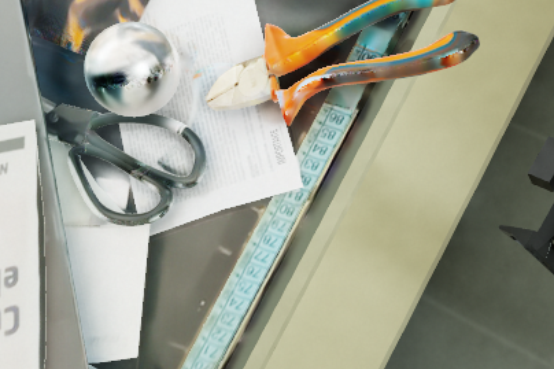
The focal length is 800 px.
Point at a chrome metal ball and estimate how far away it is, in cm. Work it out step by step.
Location: (135, 67)
Edge pixels: (98, 35), (166, 102)
Span in pixels = √((166 - 98)² + (102 - 35)²) = 95 px
Physical span ≈ 5.5 cm
Depth = focal length · physical span / span in pixels = 800 · 5.5 / 95 = 46.3 cm
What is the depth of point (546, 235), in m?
0.786
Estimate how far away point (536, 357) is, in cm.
138.6
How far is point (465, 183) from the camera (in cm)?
143.4
